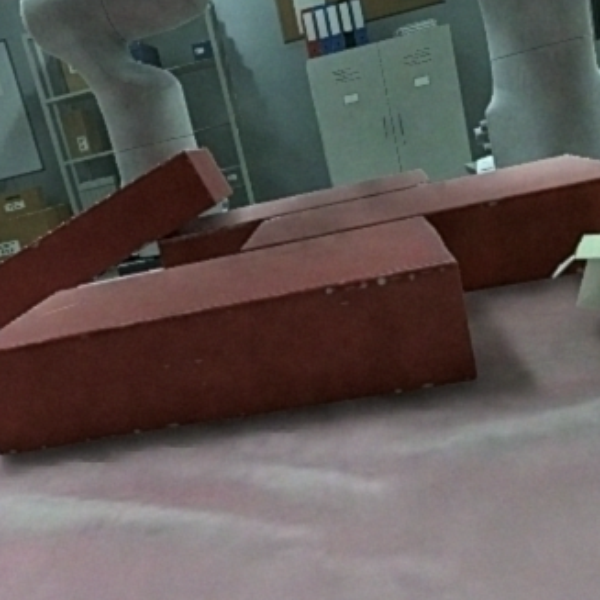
which farther the point at (101, 65) or the red brick near (208, 314) - the point at (101, 65)
the point at (175, 296) z-depth - 30 centimetres
the point at (226, 331)/the point at (147, 6) farther from lens - the point at (147, 6)
nearer the camera, the point at (116, 74) or the point at (68, 360) - the point at (68, 360)
